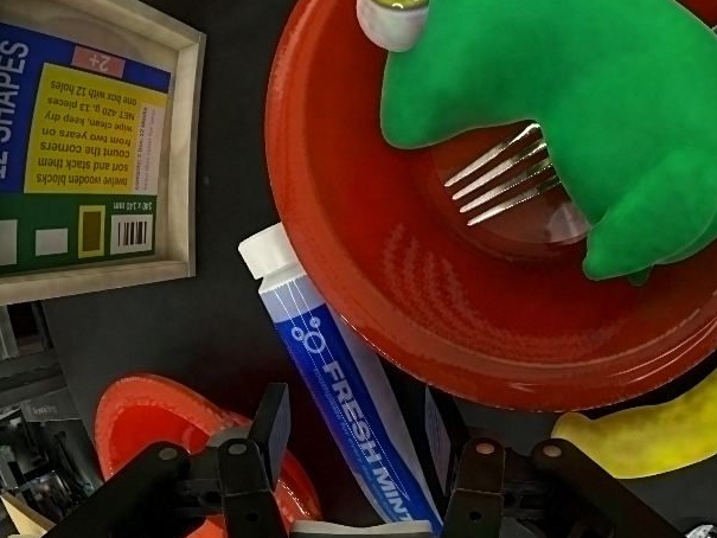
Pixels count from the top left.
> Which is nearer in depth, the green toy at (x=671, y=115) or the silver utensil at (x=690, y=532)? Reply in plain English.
Comparing how far the green toy at (x=671, y=115) and the silver utensil at (x=690, y=532) are from the camera, the nearer is the green toy.
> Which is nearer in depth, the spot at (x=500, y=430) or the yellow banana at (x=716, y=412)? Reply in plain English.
Comparing how far the spot at (x=500, y=430) and the yellow banana at (x=716, y=412) are from the camera, the nearer is the yellow banana at (x=716, y=412).
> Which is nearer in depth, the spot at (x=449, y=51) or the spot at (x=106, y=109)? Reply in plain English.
Comparing how far the spot at (x=449, y=51) and the spot at (x=106, y=109) are from the camera, the nearer is the spot at (x=449, y=51).
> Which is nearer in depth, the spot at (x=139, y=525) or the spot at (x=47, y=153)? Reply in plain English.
Comparing how far the spot at (x=139, y=525) and the spot at (x=47, y=153) are from the camera, the nearer is the spot at (x=139, y=525).
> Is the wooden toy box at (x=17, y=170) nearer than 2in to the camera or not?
no
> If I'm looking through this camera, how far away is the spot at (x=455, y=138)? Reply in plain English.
The range from the camera to the spot at (x=455, y=138) is 5.7in.
